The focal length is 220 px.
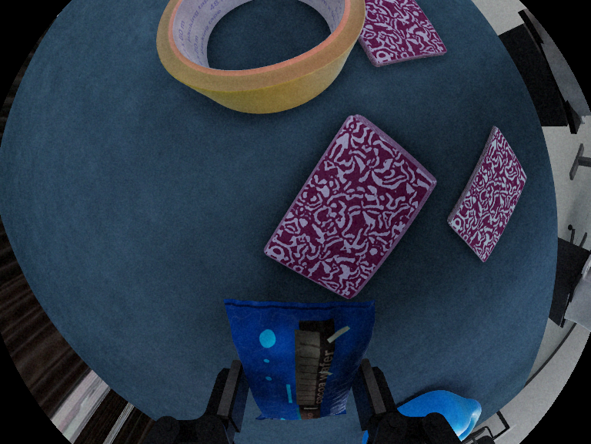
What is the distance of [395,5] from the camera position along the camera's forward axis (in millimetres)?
81

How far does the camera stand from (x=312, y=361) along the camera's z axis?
0.252ft

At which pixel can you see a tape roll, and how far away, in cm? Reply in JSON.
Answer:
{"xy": [182, 55], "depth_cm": 6.4}

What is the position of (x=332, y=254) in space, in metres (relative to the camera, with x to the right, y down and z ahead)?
(0.021, 0.018, 0.120)

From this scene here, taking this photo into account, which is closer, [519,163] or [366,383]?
[366,383]

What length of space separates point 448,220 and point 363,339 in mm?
101

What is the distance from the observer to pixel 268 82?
0.069 m

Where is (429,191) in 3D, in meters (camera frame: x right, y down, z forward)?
(0.079, -0.018, 0.111)

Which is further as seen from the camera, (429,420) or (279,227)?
(279,227)

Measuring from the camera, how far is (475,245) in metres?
0.125

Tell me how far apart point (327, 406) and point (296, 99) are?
163 millimetres

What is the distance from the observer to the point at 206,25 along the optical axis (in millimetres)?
84

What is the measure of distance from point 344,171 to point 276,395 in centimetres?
12.2

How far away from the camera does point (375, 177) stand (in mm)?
109

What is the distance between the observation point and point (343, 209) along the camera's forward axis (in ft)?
0.373

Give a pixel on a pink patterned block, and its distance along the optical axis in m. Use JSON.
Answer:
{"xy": [493, 208], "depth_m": 0.117}

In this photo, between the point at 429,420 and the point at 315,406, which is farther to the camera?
the point at 315,406

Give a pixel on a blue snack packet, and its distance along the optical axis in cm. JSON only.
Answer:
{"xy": [287, 368], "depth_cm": 7.9}

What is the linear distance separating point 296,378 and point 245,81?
0.412 ft

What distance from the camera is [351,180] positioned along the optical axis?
11.0cm
